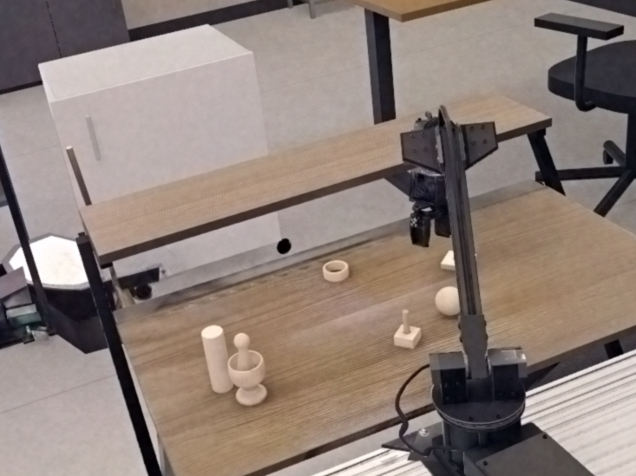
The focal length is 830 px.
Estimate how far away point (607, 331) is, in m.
1.115
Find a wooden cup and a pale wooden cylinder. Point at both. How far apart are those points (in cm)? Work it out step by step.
Wooden cup: pixel (246, 381), depth ≈ 106.3 cm
Pale wooden cylinder: pixel (219, 362), depth ≈ 109.5 cm
Gap in the image plane ≈ 4.0 cm
Depth gap = 109.5 - 106.3 = 3.2 cm
Total distance = √(gap in the image plane² + depth gap²) = √(4.0² + 3.2²) = 5.1 cm
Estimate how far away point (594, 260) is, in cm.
126.8
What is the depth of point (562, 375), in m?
2.110
